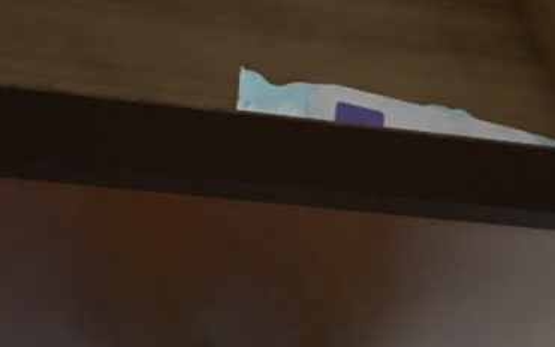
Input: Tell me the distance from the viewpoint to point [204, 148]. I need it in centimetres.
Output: 8.6
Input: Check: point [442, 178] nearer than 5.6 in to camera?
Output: Yes.
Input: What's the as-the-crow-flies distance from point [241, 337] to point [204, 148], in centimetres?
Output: 4.9
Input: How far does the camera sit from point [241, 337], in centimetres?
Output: 12.0
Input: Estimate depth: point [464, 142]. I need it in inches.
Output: 3.8
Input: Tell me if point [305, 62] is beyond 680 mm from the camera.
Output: No.
